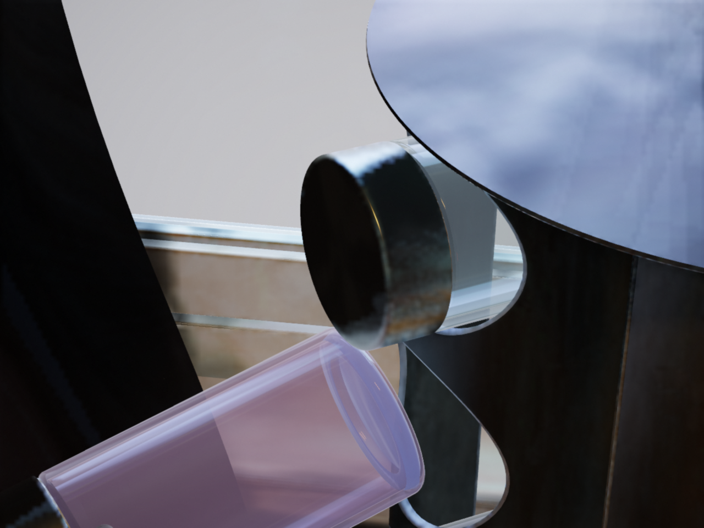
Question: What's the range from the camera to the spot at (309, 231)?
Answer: approximately 17.9 inches

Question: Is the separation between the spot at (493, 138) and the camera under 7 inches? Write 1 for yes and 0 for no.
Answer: 0

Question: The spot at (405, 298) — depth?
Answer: approximately 16.8 inches

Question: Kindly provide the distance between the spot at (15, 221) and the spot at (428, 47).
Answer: approximately 8.2 inches

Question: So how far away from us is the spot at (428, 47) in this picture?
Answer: approximately 16.8 inches

